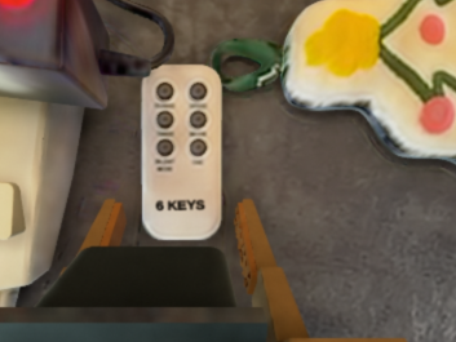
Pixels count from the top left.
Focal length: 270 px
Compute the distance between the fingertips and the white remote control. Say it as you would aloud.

Sixteen millimetres.

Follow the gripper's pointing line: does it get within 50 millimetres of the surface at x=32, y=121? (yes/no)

No.

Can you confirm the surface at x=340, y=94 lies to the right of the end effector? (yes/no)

Yes.

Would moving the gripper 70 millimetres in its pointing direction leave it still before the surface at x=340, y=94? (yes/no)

No.

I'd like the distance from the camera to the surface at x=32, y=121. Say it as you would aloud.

Ninety-seven millimetres.

